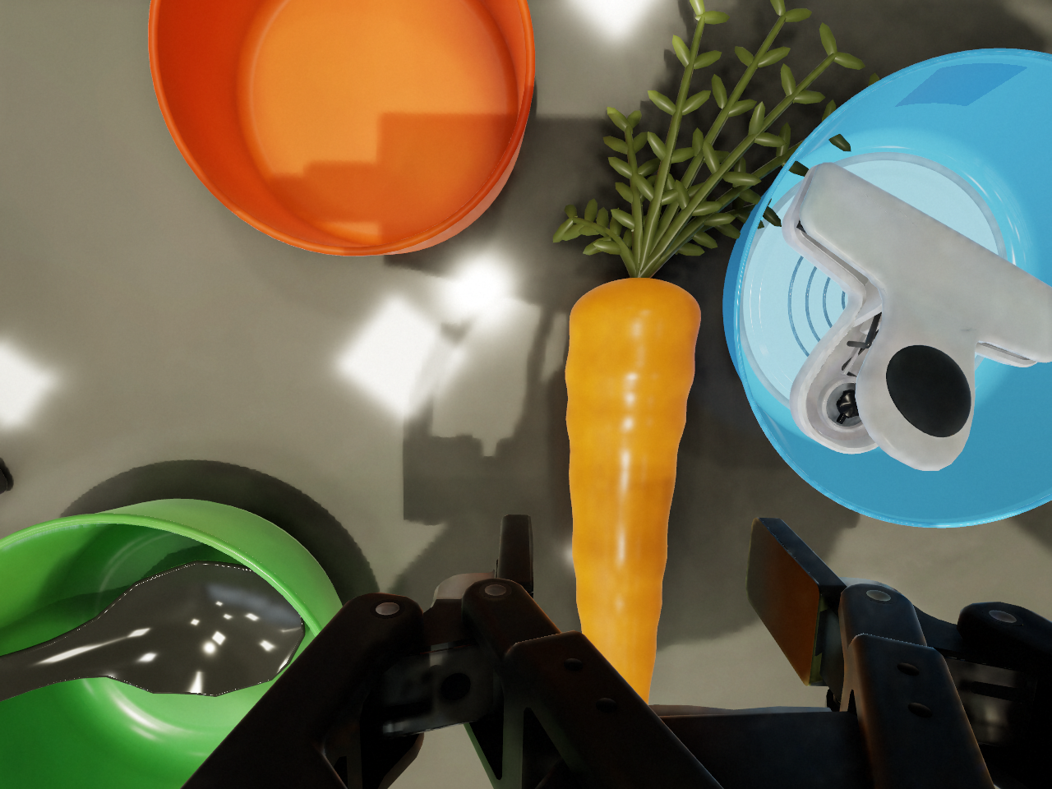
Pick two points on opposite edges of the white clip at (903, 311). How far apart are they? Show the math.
Physical size ~ 6.9 cm
Edges: (827, 447), (951, 227)
Size in the image = sqrt((951 - 827)**2 + (447 - 227)**2) = 253 px
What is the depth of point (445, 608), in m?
0.122
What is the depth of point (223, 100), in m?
0.181
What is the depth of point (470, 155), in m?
0.196
